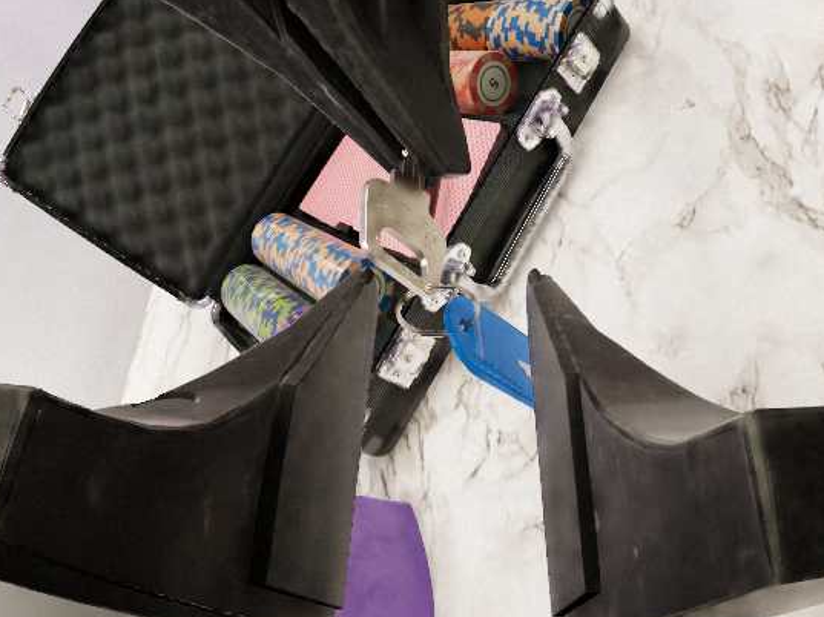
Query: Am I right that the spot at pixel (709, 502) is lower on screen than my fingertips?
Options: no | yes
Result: yes
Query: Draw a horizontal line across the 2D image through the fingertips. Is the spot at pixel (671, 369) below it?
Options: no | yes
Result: yes
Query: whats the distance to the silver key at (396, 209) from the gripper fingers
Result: 1.7 centimeters.
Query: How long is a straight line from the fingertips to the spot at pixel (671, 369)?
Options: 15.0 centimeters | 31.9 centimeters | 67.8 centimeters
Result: 15.0 centimeters
